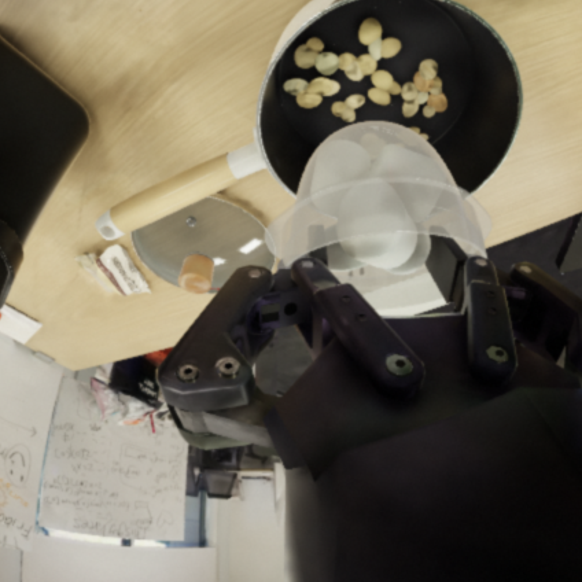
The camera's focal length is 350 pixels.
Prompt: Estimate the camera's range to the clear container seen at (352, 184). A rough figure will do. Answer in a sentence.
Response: The distance between the lens and the clear container seen at (352, 184) is 11 cm.

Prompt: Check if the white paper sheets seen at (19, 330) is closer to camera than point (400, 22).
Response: no

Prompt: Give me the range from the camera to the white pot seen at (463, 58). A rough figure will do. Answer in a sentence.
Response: The camera is separated from the white pot seen at (463, 58) by 20 cm.

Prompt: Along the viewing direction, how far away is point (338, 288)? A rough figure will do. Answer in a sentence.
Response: Point (338, 288) has a depth from the camera of 10 cm.

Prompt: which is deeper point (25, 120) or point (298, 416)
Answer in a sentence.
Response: Comparing point (298, 416) and point (25, 120), the more distant object is point (25, 120).

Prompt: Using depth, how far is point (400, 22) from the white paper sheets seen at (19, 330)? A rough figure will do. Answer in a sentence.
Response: From point (400, 22) to the white paper sheets seen at (19, 330) it is 88 cm.

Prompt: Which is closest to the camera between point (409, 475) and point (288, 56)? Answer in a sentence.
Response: When point (409, 475) and point (288, 56) are compared by distance to the camera, the closer is point (409, 475).

